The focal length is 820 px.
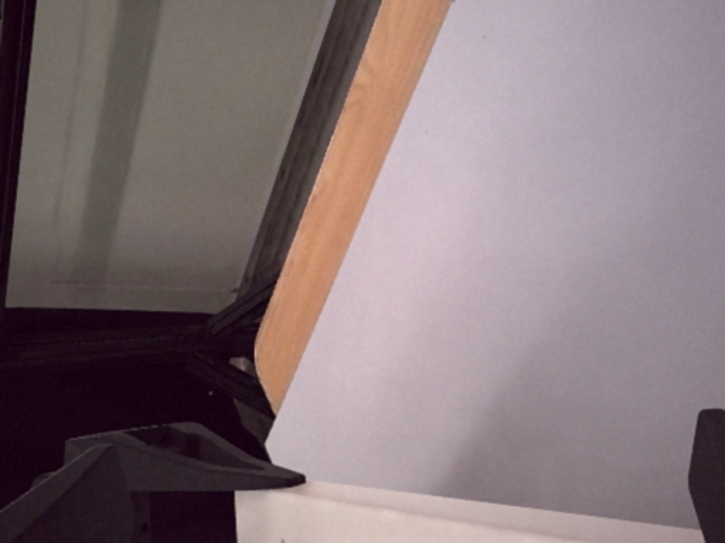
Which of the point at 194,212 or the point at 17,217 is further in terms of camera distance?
the point at 194,212

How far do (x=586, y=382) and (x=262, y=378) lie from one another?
39.9cm

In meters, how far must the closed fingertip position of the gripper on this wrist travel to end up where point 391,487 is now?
0.425

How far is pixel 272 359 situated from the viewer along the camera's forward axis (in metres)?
0.712

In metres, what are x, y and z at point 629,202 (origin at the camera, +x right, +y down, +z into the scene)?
(0.117, -0.030, 0.361)

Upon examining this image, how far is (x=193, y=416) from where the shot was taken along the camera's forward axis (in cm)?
189.8

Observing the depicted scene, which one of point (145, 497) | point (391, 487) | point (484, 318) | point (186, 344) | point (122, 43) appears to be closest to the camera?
point (145, 497)

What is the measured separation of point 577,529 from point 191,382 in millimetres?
1780

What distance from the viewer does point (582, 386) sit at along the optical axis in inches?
15.22

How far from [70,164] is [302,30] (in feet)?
1.703

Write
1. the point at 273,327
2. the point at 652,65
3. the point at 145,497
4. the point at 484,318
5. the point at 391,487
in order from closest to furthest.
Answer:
the point at 652,65 → the point at 145,497 → the point at 484,318 → the point at 391,487 → the point at 273,327

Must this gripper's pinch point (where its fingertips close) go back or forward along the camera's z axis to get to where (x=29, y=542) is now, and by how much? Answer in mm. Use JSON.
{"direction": "back", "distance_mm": 30}

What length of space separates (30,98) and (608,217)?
1328mm

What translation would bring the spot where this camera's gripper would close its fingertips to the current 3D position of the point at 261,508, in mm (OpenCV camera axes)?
(-44, 62, 193)

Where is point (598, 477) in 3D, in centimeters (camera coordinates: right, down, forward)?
(10.9, 9.5, 38.0)

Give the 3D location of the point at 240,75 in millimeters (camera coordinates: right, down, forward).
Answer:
(-240, -384, 1613)

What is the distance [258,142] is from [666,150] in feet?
4.790

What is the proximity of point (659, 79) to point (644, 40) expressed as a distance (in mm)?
19

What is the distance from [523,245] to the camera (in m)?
0.418

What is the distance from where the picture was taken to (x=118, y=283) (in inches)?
72.84

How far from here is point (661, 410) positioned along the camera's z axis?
0.349 metres

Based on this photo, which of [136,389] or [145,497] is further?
[136,389]

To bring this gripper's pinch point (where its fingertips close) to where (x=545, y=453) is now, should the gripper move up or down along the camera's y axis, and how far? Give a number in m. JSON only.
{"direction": "down", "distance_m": 0.063}

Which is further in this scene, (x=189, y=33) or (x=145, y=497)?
(x=189, y=33)

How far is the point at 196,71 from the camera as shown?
1566 millimetres

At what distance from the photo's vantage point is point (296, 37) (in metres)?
1.609

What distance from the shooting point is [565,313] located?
395mm
